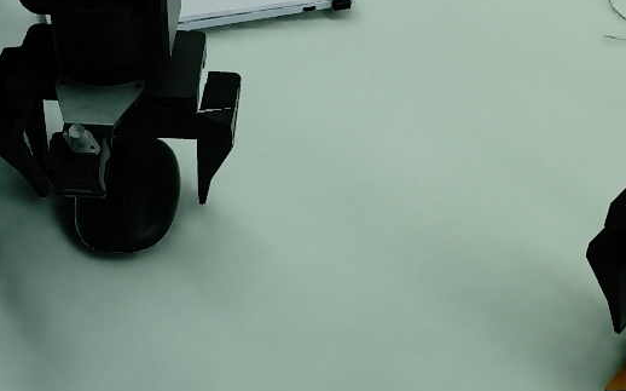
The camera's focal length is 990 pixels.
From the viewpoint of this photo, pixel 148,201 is 59 centimetres away.
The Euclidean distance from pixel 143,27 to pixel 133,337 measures 17 centimetres.
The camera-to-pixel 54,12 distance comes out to 50 centimetres.
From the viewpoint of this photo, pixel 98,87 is 53 centimetres away.
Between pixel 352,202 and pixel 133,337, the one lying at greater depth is pixel 352,202.
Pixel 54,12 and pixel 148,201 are 13 centimetres apart.
